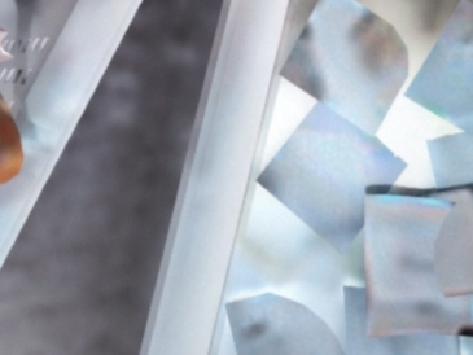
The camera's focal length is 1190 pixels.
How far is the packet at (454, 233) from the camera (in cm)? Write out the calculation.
Real span ~ 4.4 cm
Edge pixels: (447, 190), (464, 295)
Apparent span = sqrt((464 - 447)**2 + (295 - 190)**2) = 106 px
Distance = focal length * real span / apparent span = 1190 * 4.4 / 106 = 49.4 cm
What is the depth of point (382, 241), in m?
0.50
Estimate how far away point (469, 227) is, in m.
0.50
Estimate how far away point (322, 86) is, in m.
0.51
